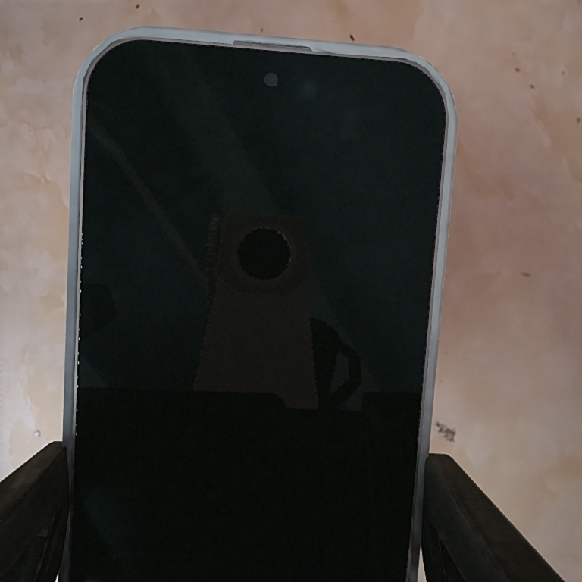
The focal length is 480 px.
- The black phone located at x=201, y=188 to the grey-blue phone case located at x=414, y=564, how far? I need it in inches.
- About 3 in.
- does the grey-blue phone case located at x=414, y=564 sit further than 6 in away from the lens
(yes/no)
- No.
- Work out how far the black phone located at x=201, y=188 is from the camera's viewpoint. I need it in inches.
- About 4 in.
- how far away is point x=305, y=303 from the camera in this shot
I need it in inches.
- About 4 in.
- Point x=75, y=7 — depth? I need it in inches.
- About 10 in.
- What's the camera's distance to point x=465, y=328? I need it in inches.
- About 10 in.
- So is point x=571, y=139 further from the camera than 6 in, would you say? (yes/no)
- Yes.
